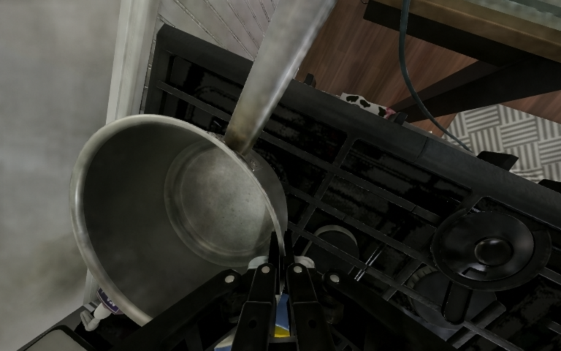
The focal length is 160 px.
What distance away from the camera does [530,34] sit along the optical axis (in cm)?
20.8

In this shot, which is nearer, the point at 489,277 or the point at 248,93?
the point at 248,93

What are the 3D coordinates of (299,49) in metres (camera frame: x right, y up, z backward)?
(0.010, 0.064, -0.083)

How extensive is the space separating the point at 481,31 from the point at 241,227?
431 millimetres

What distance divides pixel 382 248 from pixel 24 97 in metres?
0.543

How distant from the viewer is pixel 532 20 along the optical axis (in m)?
0.203

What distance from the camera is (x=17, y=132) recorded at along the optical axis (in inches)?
8.34

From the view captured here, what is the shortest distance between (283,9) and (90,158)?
0.174m

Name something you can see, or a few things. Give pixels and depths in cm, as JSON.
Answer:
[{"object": "black lid", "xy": [491, 261], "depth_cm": 17.9}, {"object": "black stovetop", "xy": [377, 126], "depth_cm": 18.8}]

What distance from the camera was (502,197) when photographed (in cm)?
17.3

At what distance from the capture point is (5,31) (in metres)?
0.174

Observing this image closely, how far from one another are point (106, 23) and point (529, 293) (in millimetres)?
726

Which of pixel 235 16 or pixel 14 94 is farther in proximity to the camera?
pixel 235 16

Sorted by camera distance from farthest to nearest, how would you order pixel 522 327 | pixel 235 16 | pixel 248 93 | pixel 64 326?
pixel 235 16, pixel 64 326, pixel 522 327, pixel 248 93

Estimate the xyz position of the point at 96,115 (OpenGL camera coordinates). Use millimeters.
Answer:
(-308, 101, -273)

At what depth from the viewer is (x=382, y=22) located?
301 millimetres

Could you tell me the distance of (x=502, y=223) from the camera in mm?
173

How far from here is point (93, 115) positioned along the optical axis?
26.9cm
